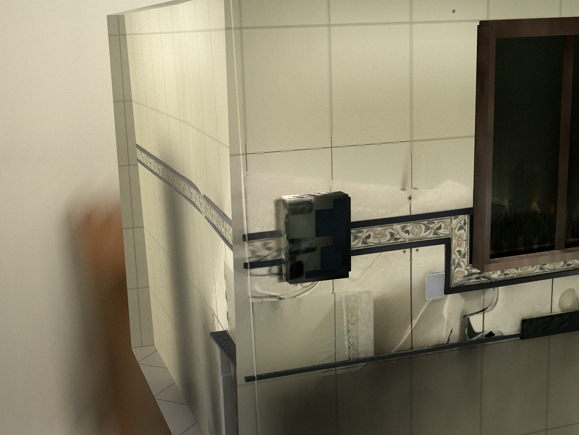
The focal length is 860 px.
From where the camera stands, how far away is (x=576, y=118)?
3.64 metres

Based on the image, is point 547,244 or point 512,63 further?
point 547,244

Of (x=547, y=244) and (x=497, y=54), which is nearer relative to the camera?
(x=497, y=54)

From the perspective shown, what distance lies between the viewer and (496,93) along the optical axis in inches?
137.43

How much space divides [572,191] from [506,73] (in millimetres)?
619

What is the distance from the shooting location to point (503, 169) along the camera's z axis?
356.9cm

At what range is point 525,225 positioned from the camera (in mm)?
3657

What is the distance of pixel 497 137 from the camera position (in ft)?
11.59

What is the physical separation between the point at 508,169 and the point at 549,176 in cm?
20.8

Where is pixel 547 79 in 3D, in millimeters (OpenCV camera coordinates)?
(1063, -567, 3557)

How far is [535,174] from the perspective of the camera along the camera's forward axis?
11.892ft

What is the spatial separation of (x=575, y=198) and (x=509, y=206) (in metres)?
0.33

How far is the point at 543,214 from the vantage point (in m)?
3.68

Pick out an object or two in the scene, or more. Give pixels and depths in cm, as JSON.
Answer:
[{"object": "wall socket", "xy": [434, 286], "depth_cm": 361.2}]

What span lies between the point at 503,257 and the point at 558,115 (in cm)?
63.2

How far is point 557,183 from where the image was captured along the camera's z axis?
3.67 metres

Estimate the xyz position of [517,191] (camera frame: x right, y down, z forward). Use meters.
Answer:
(0.952, -0.109, 3.612)
